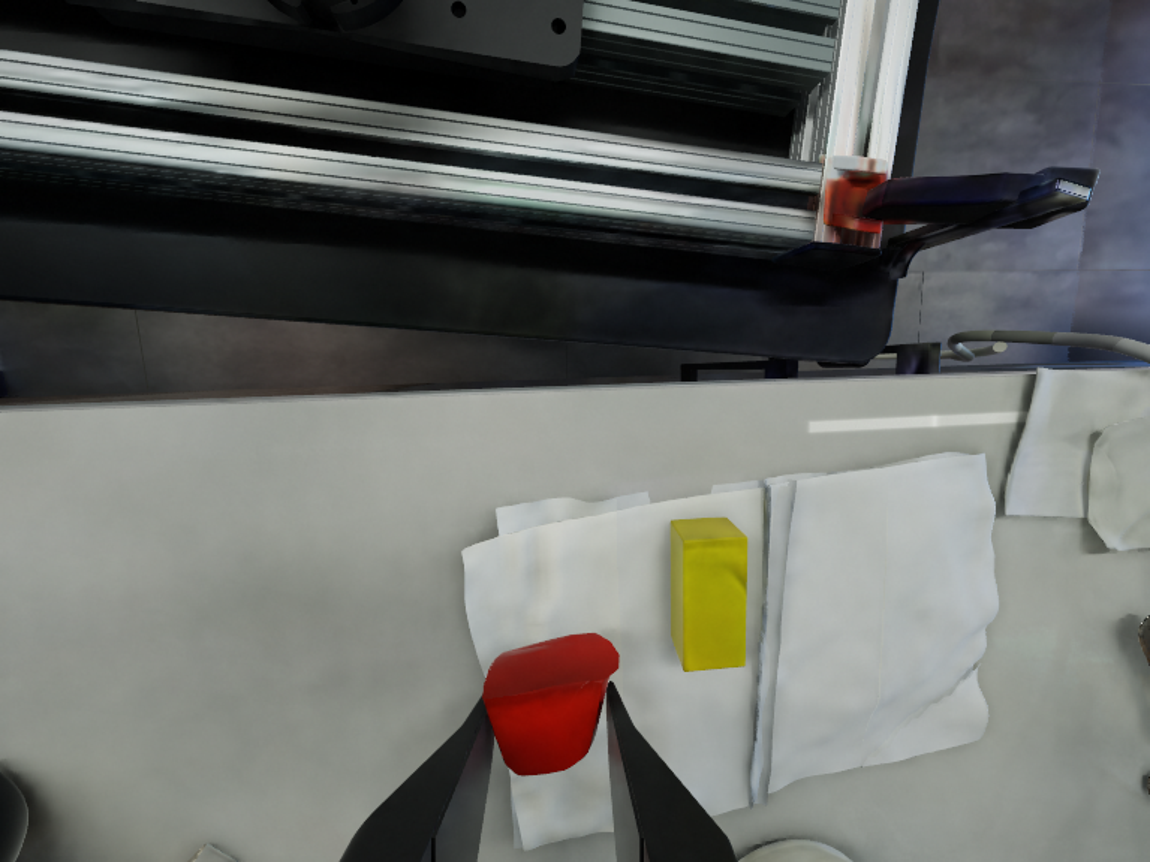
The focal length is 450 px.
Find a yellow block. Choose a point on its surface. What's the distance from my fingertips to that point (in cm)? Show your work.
Where the fingertips would meet: at (554, 695), depth ~ 17.9 cm
Yellow block: at (718, 552), depth ~ 19.6 cm
Forward = object depth - fingertip depth = 19.6 - 17.9 = 1.7 cm
Right of the fingertips ~ 7.1 cm
Down from the fingertips ~ -5.3 cm
Distance = sqrt(forward**2 + right**2 + down**2) = sqrt(1.7**2 + 7.1**2 + (-5.3)**2) = 9.0 cm
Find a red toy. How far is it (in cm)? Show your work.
Location: (563, 689)
Edge pixels: (489, 721), (606, 692)
Size in the image = sqrt((606 - 489)**2 + (721 - 692)**2) = 121 px
Physical size ~ 4.3 cm
Distance = focal length * physical size / size in the image = 450 * 4.3 / 121 = 16.0 cm
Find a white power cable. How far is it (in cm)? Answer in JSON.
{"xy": [990, 335], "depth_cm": 32.1}
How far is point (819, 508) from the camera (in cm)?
23.2
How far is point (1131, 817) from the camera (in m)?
0.29
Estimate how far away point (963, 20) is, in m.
1.06
